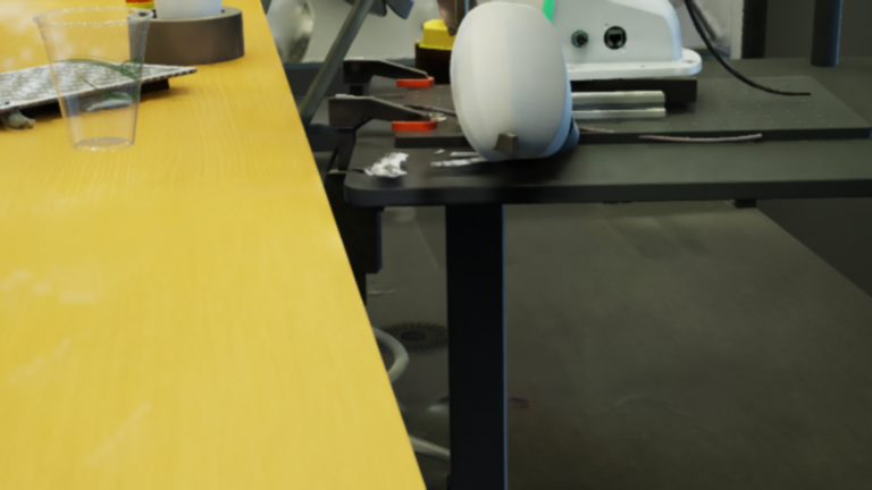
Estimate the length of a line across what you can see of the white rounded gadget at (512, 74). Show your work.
Actual size ≈ 10.1 cm
Edges: (450, 85), (566, 66)
Size in pixels = √((566 - 450)² + (85 - 66)²) = 118 px
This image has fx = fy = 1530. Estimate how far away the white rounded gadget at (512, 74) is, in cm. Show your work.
Distance from the camera = focal length · actual size / size in pixels = 1530 · 10.1 / 118 = 131.0 cm
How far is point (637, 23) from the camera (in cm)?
154.3
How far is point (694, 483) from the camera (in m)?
2.917
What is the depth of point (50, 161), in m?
1.221
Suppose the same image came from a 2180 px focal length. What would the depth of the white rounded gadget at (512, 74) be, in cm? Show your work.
Distance from the camera = focal length · actual size / size in pixels = 2180 · 10.1 / 118 = 186.6 cm
